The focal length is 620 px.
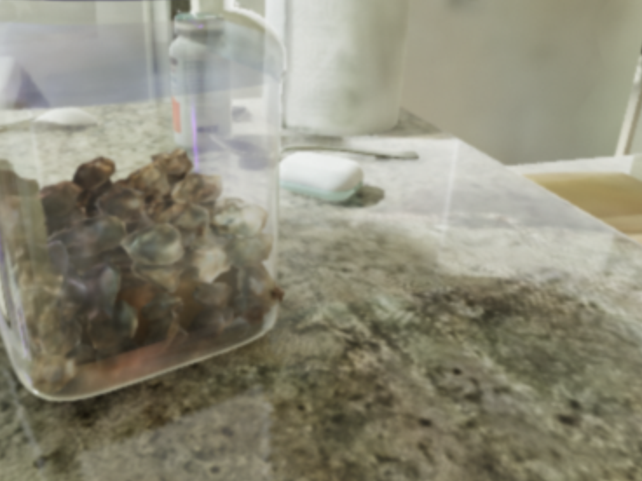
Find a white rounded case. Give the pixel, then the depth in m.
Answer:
(323,183), 0.420 m

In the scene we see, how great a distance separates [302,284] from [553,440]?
14.1 centimetres

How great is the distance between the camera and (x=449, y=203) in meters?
0.440

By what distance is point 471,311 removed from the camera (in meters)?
0.319

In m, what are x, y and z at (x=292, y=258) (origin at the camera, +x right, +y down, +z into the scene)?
(-0.017, 0.010, 0.356)

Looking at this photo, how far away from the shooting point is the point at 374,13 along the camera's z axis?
51.9 cm

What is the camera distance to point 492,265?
36.2 cm

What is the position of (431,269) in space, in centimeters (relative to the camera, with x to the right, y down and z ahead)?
(6.2, 1.6, 35.4)

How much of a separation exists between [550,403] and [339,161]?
0.232 m

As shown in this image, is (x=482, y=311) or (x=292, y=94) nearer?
(x=482, y=311)

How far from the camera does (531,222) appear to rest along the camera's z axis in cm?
41.8

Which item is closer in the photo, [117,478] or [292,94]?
[117,478]

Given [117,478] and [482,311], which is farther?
[482,311]

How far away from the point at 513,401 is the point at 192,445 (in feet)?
0.424

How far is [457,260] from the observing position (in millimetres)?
365

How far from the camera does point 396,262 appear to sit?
1.179 feet

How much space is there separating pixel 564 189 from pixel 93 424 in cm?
63.3

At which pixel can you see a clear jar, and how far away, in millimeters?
[161,237], 226 millimeters

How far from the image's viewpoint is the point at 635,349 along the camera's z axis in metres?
0.298
